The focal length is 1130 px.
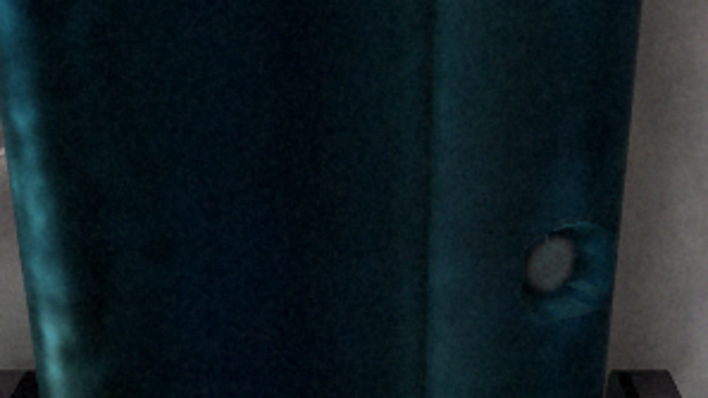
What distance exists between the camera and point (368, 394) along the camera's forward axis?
0.119 m

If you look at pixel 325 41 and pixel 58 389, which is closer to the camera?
pixel 325 41

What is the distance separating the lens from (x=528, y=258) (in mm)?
118

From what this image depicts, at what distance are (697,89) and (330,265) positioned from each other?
5.0cm

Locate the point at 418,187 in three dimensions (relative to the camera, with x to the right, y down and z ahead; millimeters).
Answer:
(6, -1, 114)

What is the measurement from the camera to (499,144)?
109mm

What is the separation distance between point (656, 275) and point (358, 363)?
0.044m

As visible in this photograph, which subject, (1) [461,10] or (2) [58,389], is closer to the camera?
(1) [461,10]

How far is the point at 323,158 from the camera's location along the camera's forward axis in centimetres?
10.9

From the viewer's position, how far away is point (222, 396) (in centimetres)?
12.0

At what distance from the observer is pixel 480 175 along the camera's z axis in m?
0.110

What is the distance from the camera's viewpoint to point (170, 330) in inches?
4.65

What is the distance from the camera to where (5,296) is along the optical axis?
0.465 feet

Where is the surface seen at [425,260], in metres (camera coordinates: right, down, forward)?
(0.007, 0.006, 0.117)

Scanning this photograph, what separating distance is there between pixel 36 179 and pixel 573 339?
5.9cm

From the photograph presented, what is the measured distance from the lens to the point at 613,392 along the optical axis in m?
0.139

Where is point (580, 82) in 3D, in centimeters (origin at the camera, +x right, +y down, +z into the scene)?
(2.2, -1.1, 10.8)

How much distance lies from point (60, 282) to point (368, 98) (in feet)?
0.132

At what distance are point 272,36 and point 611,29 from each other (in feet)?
0.105

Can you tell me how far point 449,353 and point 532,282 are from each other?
1.2cm
